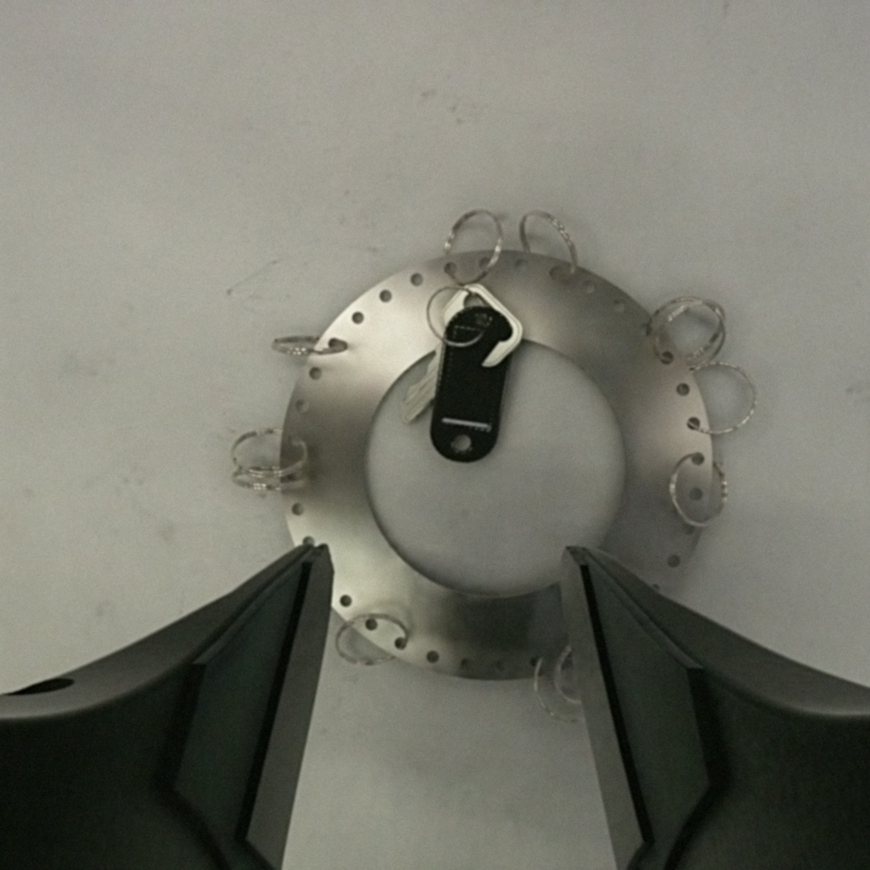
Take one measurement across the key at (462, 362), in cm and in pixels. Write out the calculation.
Physical size: about 5.5 cm
Edge pixels: (439, 454), (482, 285)
Apparent size = sqrt((482 - 439)^2 + (454 - 285)^2) = 174 px
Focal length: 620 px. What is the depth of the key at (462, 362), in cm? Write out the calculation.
Distance from the camera = focal length * physical size / apparent size = 620 * 5.5 / 174 = 19.6 cm
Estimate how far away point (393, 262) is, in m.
0.20
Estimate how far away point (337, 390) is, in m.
0.20
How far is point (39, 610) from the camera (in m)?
0.21
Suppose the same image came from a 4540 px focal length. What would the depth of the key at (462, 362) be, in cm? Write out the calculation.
Distance from the camera = focal length * physical size / apparent size = 4540 * 5.5 / 174 = 143.5 cm
